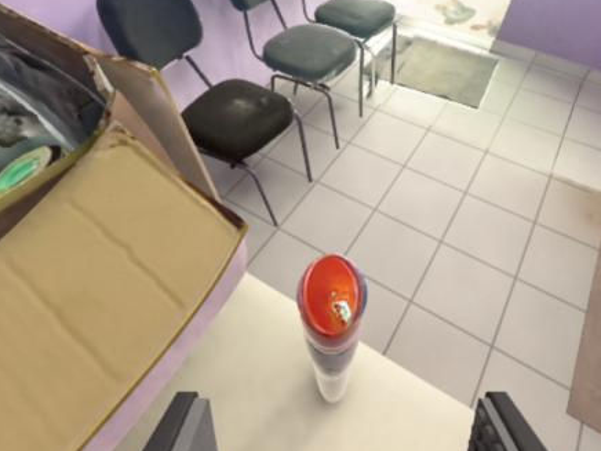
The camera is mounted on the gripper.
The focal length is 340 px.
Query: From where the camera is, is the red capped bottle at (328, 324) the more distant one compared to the point at (21, 170)?
(A) Yes
(B) No
Result: (B)
Query: whats closer to the camera the point at (331, 277) or the point at (326, 222)
(A) the point at (331, 277)
(B) the point at (326, 222)
Result: (A)
Query: Estimate the true distance between the red capped bottle at (328, 324) and the point at (21, 170).
(A) 11 centimeters
(B) 20 centimeters
Result: (B)
Query: How far is the point at (152, 90) from me, looking through this camera?
(A) 25 centimeters
(B) 44 centimeters
(C) 77 centimeters
Result: (A)
Query: What depth would a depth sensor at the camera report for the point at (368, 298)?
(A) 139 centimeters
(B) 83 centimeters
Result: (A)
Query: Is the point at (195, 248) more in the foreground than the point at (372, 171)?
(A) No
(B) Yes
Result: (B)
